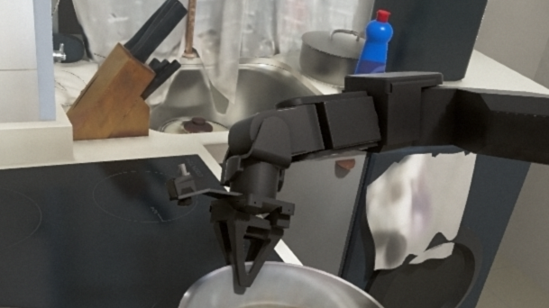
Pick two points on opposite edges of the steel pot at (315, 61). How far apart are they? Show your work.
Real span ≈ 7.7 cm
Opposite edges: (319, 81), (329, 54)
Apparent span = sqrt((329 - 319)^2 + (81 - 54)^2) = 29 px
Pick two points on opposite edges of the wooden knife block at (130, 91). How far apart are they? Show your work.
Real span ≈ 16.7 cm
Opposite edges: (96, 139), (149, 66)
Apparent span = sqrt((149 - 96)^2 + (139 - 66)^2) = 90 px
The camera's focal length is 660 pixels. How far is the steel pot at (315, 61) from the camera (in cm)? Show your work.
Depth = focal length * real span / apparent span = 660 * 7.7 / 29 = 175.2 cm
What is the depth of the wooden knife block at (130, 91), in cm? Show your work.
Depth = focal length * real span / apparent span = 660 * 16.7 / 90 = 122.5 cm
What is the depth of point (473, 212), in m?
1.886
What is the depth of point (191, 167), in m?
1.171
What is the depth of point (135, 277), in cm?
88.5
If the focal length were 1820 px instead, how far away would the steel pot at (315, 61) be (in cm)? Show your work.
Depth = focal length * real span / apparent span = 1820 * 7.7 / 29 = 483.2 cm
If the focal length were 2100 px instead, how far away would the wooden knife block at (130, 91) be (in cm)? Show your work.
Depth = focal length * real span / apparent span = 2100 * 16.7 / 90 = 389.7 cm
